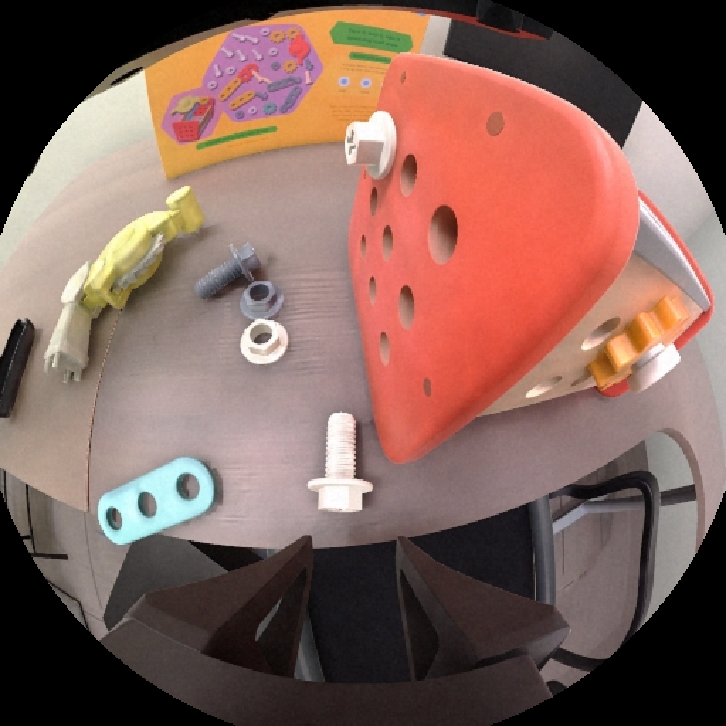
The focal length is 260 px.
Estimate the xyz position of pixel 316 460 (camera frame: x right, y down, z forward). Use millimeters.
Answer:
(-26, 55, 142)

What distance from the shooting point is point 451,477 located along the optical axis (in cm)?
14.8

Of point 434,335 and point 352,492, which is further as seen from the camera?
point 352,492

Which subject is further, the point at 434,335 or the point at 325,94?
the point at 325,94

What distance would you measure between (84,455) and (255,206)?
0.275 meters

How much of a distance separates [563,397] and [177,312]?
327 millimetres

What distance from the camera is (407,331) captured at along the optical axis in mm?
94

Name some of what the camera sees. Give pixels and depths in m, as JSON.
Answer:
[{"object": "white nut", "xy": [277, 345], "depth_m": 0.161}, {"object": "white hex head bolt", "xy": [345, 482], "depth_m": 0.110}, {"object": "orange gear", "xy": [618, 365], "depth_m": 0.060}, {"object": "yellow toy saw", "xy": [68, 355], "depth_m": 0.108}, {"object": "grey nut", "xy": [274, 294], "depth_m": 0.168}, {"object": "white peg", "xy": [654, 366], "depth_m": 0.053}]

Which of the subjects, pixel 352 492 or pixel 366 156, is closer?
pixel 366 156

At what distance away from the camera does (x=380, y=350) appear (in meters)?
0.133

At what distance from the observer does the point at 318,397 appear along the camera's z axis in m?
0.157

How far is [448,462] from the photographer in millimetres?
152

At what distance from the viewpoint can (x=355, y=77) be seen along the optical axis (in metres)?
0.221

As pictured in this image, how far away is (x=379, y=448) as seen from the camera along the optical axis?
0.493ft

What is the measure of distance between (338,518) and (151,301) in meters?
0.215

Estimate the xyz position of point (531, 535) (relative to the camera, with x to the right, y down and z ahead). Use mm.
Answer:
(322, 330, 359)

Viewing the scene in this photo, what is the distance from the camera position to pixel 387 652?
240 millimetres

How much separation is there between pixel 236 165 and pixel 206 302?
0.255 meters
